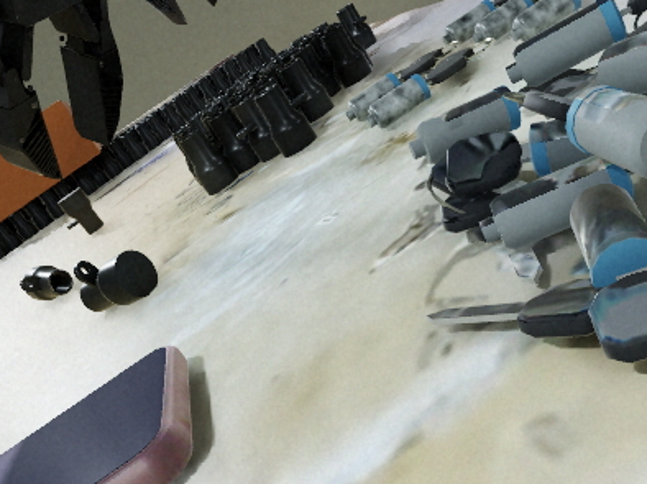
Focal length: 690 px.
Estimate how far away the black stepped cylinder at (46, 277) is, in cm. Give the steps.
Real span ≈ 2.5 cm
Edge pixels: (46, 265), (46, 300)
Span in pixels = 300 - 265 = 35 px
Distance = focal length · real span / span in pixels = 690 · 2.5 / 35 = 49.3 cm
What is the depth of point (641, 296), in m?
0.121
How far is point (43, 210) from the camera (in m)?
1.029
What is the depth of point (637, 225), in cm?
13.5
